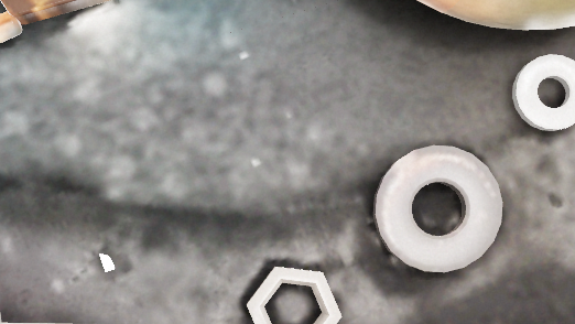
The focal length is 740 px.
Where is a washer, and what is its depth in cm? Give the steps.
Pixel: (427, 256)
Edges: (373, 208), (502, 208)
Apparent size = 502 − 373 = 129 px
True size ≈ 2.0 cm
Depth = focal length × true size / apparent size = 740 × 2.0 / 129 = 11.5 cm
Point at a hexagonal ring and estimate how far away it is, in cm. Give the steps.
Pixel: (331, 315)
Edges: (246, 305), (341, 316)
Apparent size = √((341 − 246)² + (316 − 305)²) = 96 px
True size ≈ 1.4 cm
Depth = focal length × true size / apparent size = 740 × 1.4 / 96 = 10.8 cm
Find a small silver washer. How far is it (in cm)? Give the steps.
Pixel: (561, 115)
Edges: (544, 56), (544, 129)
Apparent size = 129 − 56 = 73 px
True size ≈ 1.1 cm
Depth = focal length × true size / apparent size = 740 × 1.1 / 73 = 11.2 cm
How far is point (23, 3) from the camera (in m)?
0.112
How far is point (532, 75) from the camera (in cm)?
11.5
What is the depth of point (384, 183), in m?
0.114
